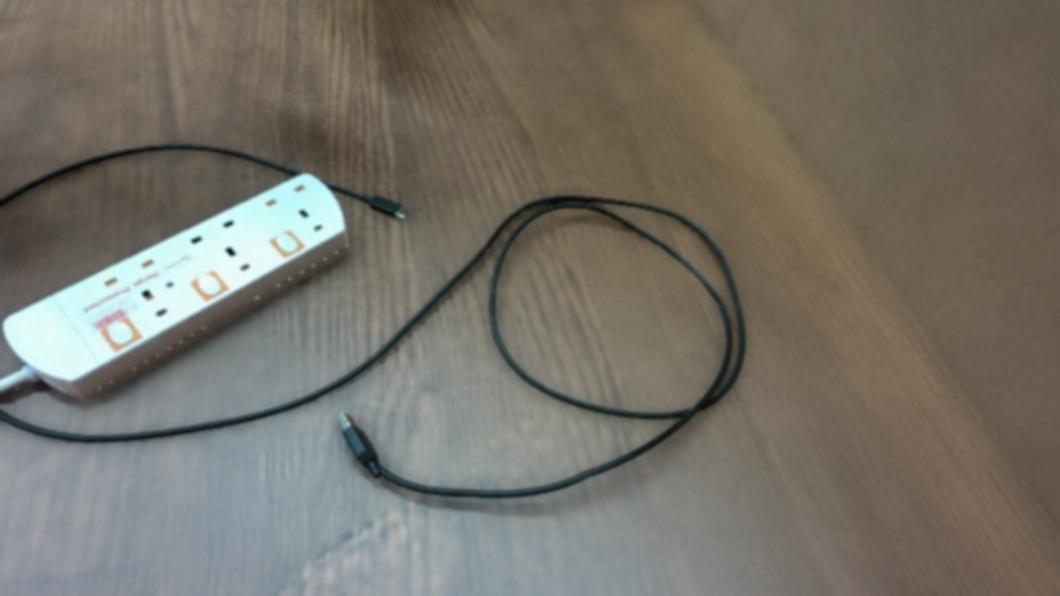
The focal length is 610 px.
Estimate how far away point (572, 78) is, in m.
0.596
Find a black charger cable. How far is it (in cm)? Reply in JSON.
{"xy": [388, 475], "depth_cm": 33.7}
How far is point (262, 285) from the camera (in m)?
0.394
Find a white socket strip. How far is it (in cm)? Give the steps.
Pixel: (227, 257)
Endpoints: (159, 243), (203, 335)
Size in pixels = sqrt((203 - 159)^2 + (335 - 243)^2) = 102 px
Physical size: about 6.8 cm
Depth = focal length * physical size / size in pixels = 610 * 6.8 / 102 = 40.7 cm
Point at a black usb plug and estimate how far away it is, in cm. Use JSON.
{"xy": [361, 439], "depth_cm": 34.3}
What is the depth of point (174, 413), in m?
0.356
